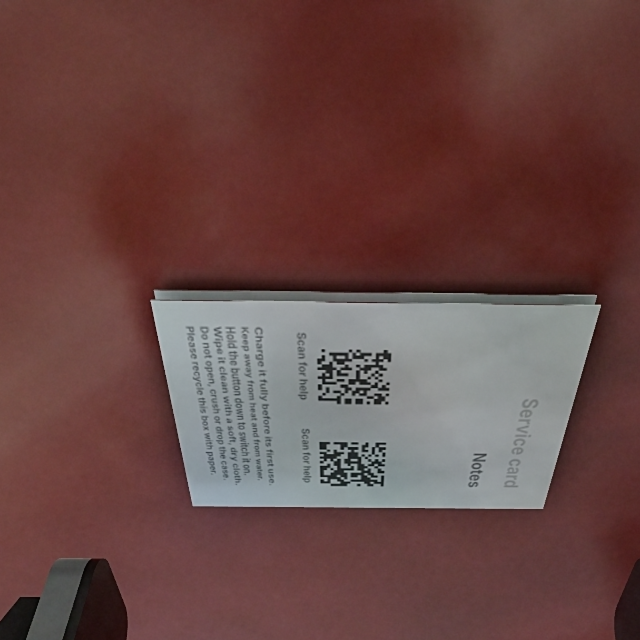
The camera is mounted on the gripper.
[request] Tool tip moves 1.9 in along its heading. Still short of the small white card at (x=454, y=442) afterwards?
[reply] no
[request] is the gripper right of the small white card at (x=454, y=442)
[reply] no
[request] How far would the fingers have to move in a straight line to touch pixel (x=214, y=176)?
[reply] Pixel (x=214, y=176) sits 0.066 m from the gripper's fingertips.
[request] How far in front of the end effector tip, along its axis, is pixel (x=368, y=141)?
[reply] For the fingertips to be even with pixel (x=368, y=141), the arm must advance 0.029 m.
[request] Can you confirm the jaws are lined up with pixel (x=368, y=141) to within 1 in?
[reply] no
